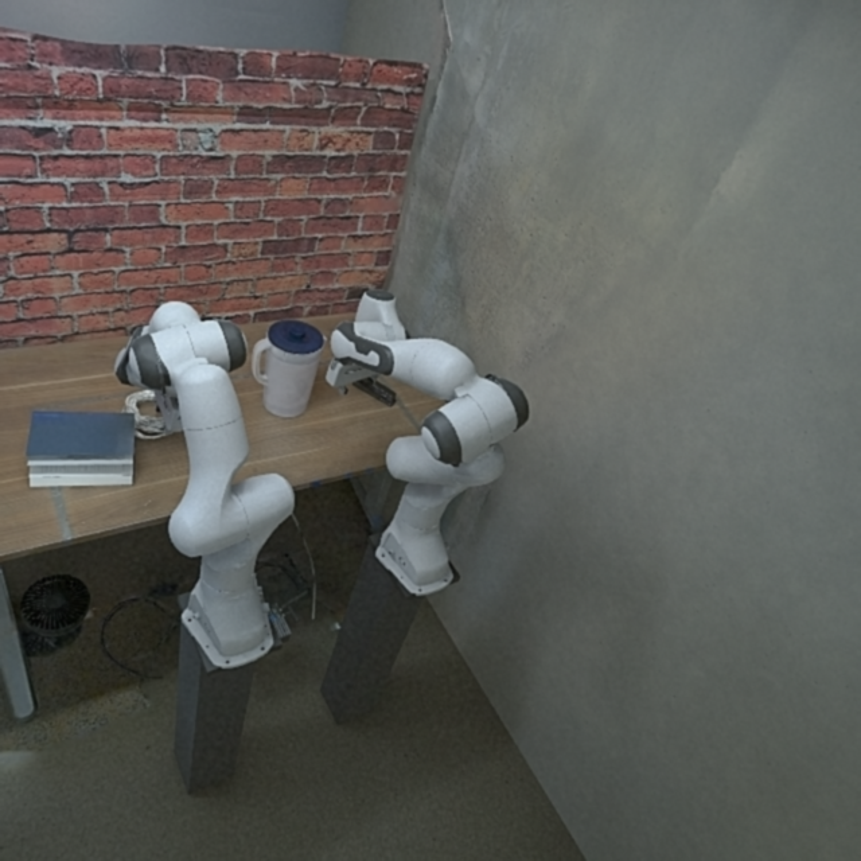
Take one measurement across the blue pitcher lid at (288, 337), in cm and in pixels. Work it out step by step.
Physical span ≈ 15.5 cm
Edges: (268, 337), (322, 337)
Apparent span = 322 - 268 = 54 px
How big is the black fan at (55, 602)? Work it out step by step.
Physical span ≈ 21.8 cm
Edges: (55, 574), (55, 636)
Apparent span = 636 - 574 = 62 px
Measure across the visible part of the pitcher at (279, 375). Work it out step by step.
Physical span ≈ 17.5 cm
Edges: (253, 370), (313, 383)
Apparent span = sqrt((313 - 253)^2 + (383 - 370)^2) = 61 px
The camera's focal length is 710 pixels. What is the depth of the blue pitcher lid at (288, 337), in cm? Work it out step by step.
Distance from the camera = focal length * physical span / apparent span = 710 * 15.5 / 54 = 203.8 cm
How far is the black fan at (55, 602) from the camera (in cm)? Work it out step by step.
Distance from the camera = focal length * physical span / apparent span = 710 * 21.8 / 62 = 249.6 cm
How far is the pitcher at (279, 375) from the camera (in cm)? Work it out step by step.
Distance from the camera = focal length * physical span / apparent span = 710 * 17.5 / 61 = 203.7 cm
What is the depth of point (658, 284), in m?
1.677
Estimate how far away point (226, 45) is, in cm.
247.4
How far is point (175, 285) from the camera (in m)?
2.189
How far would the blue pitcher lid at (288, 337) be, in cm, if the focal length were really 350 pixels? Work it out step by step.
Distance from the camera = focal length * physical span / apparent span = 350 * 15.5 / 54 = 100.5 cm
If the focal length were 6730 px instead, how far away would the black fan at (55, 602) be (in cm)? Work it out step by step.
Distance from the camera = focal length * physical span / apparent span = 6730 * 21.8 / 62 = 2366.4 cm
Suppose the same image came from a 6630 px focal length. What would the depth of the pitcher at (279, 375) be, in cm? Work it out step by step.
Distance from the camera = focal length * physical span / apparent span = 6630 * 17.5 / 61 = 1902.0 cm
